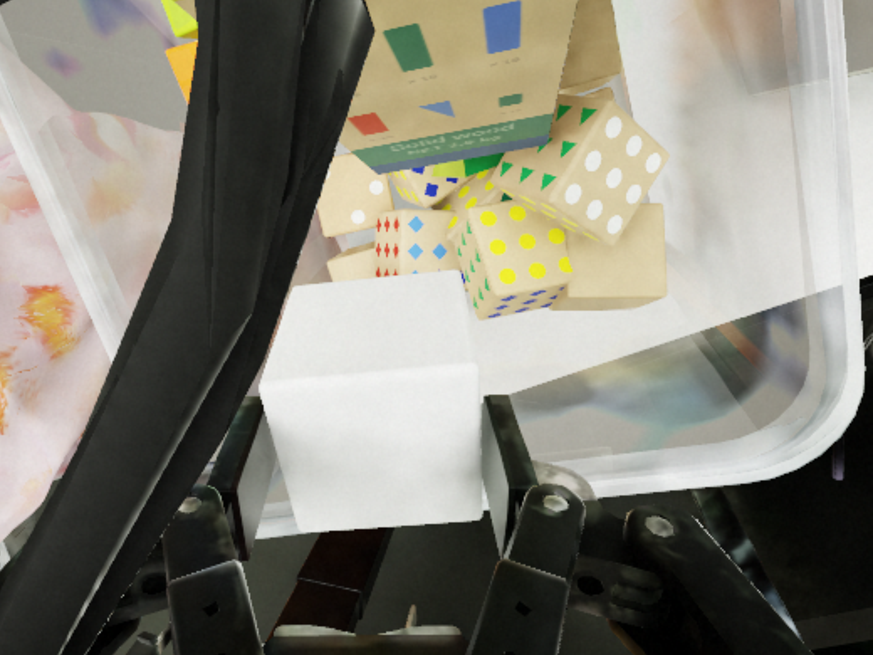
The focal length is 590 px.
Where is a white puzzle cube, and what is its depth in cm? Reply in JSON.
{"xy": [412, 435], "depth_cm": 14.9}
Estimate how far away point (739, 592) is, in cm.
9.7
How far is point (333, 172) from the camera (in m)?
0.42
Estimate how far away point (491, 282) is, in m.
0.33
